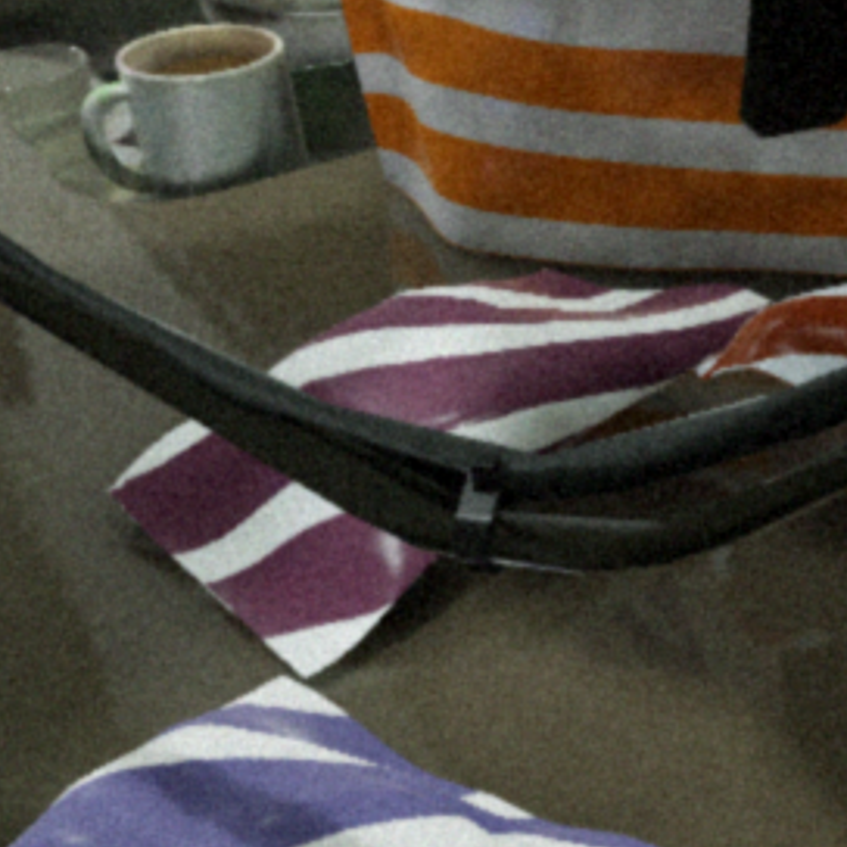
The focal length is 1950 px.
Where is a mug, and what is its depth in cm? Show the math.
Pixel: (222, 88)
Endpoints: (84, 134), (292, 89)
Size in pixels = √((292 − 84)² + (134 − 89)²) = 213 px
Physical size ≈ 10.8 cm
Distance from the camera = focal length × physical size ÷ size in pixels = 1950 × 10.8 ÷ 213 = 98.9 cm
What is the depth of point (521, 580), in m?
0.346
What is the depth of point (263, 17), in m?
1.069
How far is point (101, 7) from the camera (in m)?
1.218
